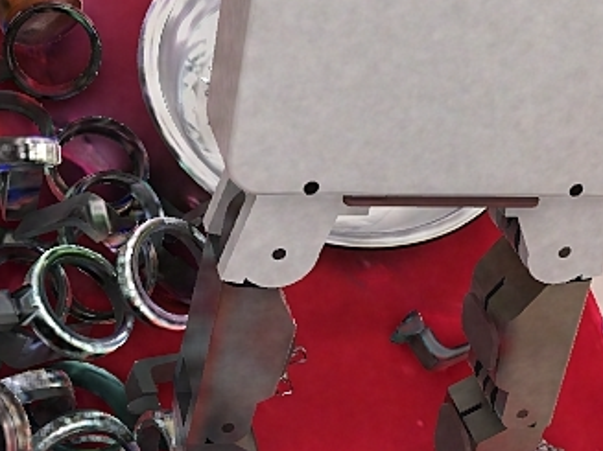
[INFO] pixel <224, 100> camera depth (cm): 33
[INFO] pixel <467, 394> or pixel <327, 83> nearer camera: pixel <327, 83>
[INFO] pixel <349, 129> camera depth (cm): 33
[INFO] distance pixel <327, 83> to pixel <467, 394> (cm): 19
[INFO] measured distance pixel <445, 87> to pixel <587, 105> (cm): 5
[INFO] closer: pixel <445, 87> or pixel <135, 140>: pixel <445, 87>
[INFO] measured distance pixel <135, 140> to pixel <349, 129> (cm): 37
